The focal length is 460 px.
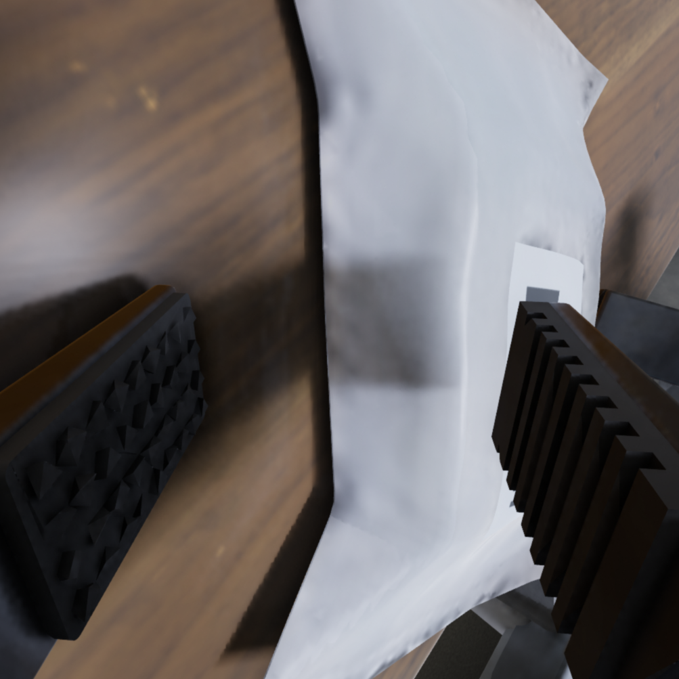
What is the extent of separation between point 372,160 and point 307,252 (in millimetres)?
24

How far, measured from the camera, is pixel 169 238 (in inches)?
3.21

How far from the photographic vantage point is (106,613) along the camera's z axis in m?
0.084

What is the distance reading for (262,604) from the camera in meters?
0.106

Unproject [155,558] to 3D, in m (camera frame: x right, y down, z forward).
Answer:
(-0.035, 0.042, 0.089)

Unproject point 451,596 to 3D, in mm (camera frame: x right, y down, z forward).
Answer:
(30, 70, 125)

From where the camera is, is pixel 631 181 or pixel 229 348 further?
pixel 631 181

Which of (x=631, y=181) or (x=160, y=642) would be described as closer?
(x=160, y=642)

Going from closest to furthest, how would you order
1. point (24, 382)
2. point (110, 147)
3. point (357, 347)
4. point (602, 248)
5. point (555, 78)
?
point (24, 382) → point (110, 147) → point (357, 347) → point (555, 78) → point (602, 248)

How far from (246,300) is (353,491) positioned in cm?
4.8

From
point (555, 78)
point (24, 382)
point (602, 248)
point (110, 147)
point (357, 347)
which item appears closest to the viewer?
point (24, 382)

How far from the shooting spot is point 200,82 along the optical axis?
0.266 feet

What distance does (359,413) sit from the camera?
0.098 metres

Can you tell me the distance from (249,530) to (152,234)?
0.213ft

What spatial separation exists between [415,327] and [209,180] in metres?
0.047

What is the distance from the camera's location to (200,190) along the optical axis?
3.30 inches

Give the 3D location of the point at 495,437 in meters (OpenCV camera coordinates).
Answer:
(0.025, 0.016, 0.073)

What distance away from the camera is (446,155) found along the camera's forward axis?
0.082 meters

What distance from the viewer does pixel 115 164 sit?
0.075 m

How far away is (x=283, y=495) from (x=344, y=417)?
0.024 m

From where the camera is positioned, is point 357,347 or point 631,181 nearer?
point 357,347

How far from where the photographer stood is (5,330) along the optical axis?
6.9 centimetres

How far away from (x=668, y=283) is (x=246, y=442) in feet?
4.124
